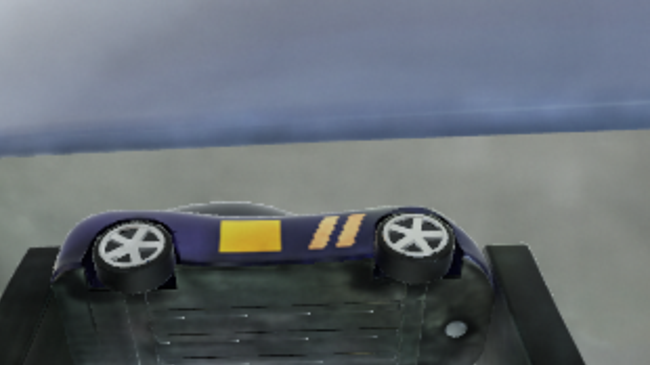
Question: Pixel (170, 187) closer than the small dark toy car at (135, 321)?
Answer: Nope.

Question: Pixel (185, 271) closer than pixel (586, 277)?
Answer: Yep.

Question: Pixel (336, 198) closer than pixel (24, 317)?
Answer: Nope.

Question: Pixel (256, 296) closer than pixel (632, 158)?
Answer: Yep.

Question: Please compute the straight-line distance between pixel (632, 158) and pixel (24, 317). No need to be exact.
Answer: Approximately 14 cm.

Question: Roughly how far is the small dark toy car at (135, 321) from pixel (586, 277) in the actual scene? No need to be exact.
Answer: Approximately 14 cm.

